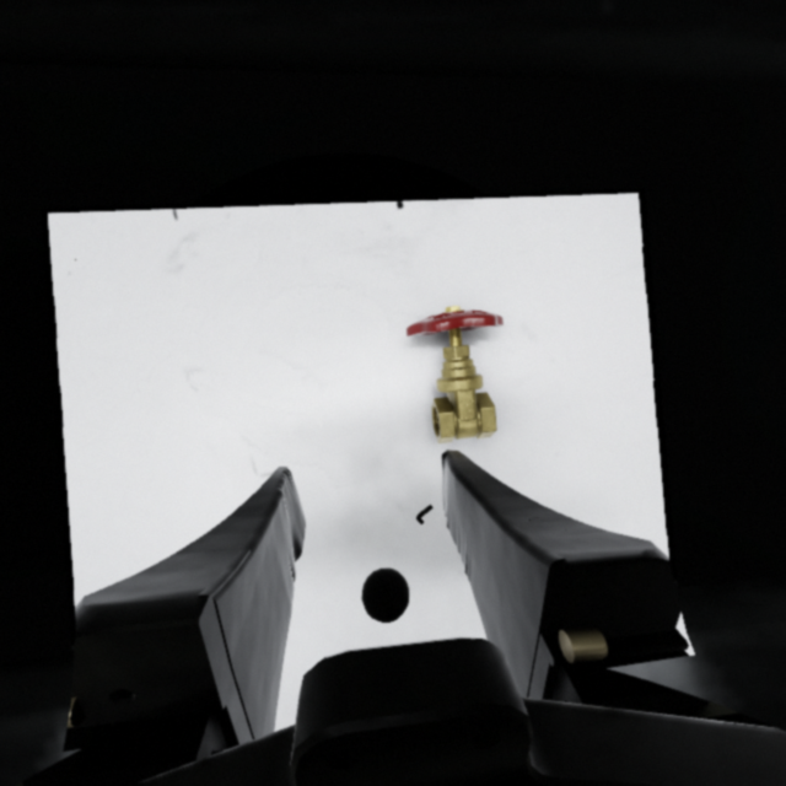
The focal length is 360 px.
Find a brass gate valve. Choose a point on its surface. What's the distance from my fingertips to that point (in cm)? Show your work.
Where the fingertips would meet: at (373, 483), depth ≈ 12.7 cm
Brass gate valve: at (458, 385), depth ≈ 18.8 cm
Ahead = object depth - fingertip depth = 18.8 - 12.7 = 6.1 cm
Right of the fingertips ≈ 4.1 cm
Down from the fingertips ≈ -3.6 cm
Straight-line distance = √(ahead² + right² + down²) = √(6.1² + 4.1² + (-3.6)²) = 8.2 cm
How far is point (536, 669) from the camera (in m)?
0.067
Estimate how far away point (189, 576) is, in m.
0.062
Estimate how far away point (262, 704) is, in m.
0.072
